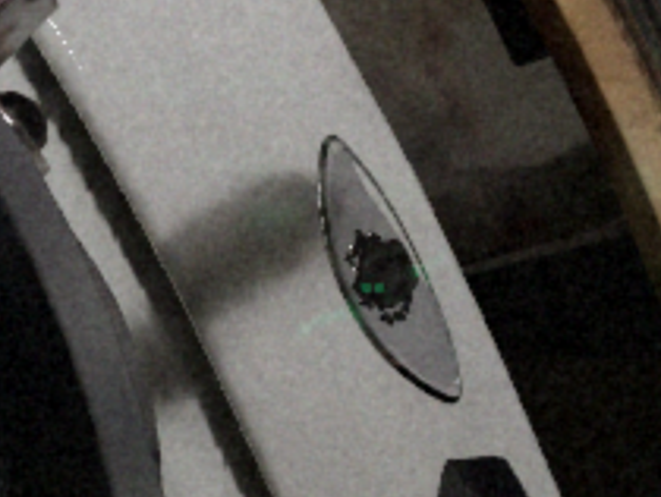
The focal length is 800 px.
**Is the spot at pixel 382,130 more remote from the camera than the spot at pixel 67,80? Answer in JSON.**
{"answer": true}

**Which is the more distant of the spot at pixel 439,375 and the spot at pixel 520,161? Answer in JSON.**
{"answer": "spot at pixel 520,161"}

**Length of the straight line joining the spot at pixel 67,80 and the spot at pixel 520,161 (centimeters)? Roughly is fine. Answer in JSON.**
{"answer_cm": 103}

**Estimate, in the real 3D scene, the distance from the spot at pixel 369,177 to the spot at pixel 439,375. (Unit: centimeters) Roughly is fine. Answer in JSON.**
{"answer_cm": 7}

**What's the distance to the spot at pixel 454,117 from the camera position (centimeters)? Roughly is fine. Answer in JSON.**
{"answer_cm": 117}

